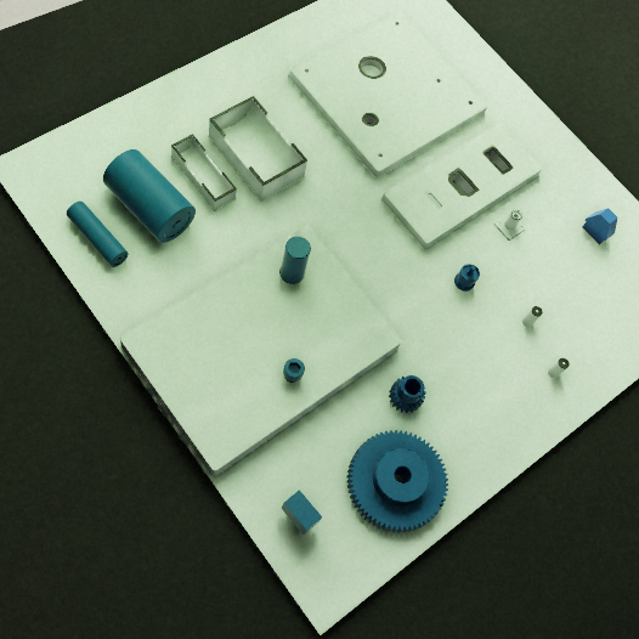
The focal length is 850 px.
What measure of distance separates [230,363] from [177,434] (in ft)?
0.179

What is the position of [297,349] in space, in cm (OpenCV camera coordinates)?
(-1.4, 1.9, 54.7)

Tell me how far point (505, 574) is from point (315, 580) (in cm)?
12.0

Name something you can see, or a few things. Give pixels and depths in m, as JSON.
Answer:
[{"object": "small blue block", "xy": [595, 227], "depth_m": 0.617}, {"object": "large blue gear", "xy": [368, 479], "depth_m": 0.523}, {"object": "blue short cylinder", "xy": [297, 259], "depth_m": 0.534}, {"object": "small blue gear", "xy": [402, 384], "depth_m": 0.539}, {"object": "thin blue rod", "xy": [84, 225], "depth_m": 0.563}, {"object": "thick blue cylinder", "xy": [123, 181], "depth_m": 0.562}]

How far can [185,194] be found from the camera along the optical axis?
0.597 m

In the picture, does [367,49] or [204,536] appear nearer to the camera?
[204,536]

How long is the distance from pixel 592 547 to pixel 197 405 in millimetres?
266

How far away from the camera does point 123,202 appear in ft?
1.869

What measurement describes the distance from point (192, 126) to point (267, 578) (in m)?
0.323

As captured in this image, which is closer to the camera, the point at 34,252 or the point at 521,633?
the point at 521,633

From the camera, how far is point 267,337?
21.56 inches

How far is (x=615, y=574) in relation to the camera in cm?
53.6

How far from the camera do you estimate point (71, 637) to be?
1.574ft

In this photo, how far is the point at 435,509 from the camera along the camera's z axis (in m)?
0.521

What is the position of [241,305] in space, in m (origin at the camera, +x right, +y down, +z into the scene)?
(-0.051, -0.009, 0.554)

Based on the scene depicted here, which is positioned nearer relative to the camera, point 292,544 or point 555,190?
point 292,544

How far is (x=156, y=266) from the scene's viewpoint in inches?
22.52

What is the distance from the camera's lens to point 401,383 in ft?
1.770
